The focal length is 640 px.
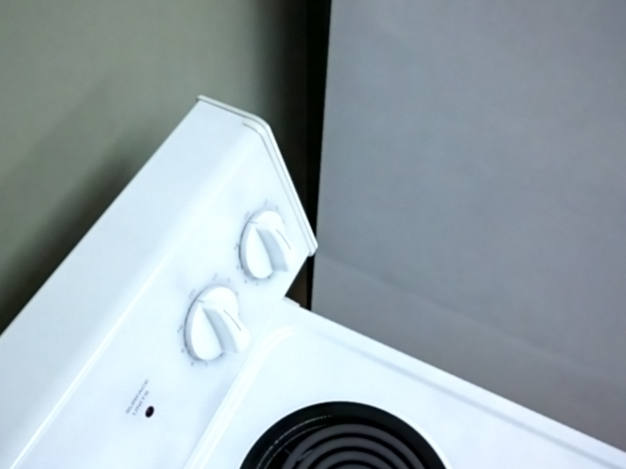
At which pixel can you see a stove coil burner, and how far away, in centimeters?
[404,449], 56.0 centimeters

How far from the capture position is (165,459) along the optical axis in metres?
0.418

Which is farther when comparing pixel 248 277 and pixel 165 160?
pixel 248 277

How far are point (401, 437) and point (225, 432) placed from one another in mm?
156

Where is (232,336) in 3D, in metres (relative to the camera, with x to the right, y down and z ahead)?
(-0.052, 0.067, 0.419)

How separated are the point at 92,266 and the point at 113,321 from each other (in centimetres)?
3.9

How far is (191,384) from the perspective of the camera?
1.409 feet

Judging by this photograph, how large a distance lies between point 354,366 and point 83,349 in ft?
1.038

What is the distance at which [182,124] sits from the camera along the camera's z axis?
0.451 m

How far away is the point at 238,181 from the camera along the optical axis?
440 millimetres

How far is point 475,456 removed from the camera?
0.571 metres

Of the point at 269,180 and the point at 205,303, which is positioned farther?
the point at 269,180

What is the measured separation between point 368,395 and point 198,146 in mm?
294

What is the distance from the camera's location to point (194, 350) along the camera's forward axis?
16.32 inches

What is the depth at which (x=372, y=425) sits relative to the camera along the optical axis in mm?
584

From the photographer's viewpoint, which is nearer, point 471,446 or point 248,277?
point 248,277

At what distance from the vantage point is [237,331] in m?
0.417

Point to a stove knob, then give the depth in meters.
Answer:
(215, 329), 0.420 meters

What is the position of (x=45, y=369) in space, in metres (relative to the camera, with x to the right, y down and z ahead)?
(-0.144, 0.073, 0.345)
